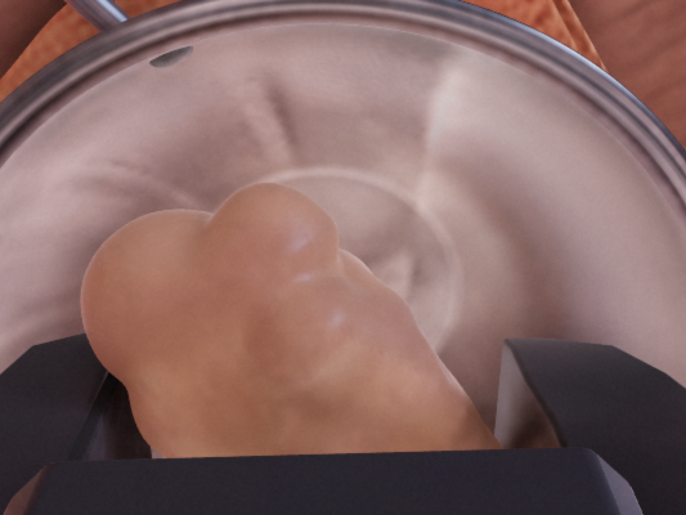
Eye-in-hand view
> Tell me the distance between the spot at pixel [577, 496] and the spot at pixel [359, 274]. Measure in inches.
2.2in
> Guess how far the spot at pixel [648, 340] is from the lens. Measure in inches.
4.9in
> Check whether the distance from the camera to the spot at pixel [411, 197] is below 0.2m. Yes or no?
yes
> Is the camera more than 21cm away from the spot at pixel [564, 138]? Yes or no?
no
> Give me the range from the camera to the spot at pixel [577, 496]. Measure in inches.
1.5in
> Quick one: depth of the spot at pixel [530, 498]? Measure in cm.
3.9cm
